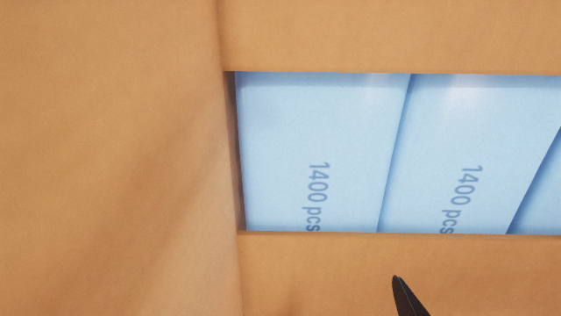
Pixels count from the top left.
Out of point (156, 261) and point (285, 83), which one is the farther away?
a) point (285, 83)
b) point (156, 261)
a)
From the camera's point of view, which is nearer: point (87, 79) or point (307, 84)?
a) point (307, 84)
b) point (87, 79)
b)
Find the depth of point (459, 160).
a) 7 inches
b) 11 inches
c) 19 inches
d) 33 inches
a)
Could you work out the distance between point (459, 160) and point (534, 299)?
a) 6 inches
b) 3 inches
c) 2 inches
a)
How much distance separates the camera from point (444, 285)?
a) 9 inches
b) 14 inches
a)
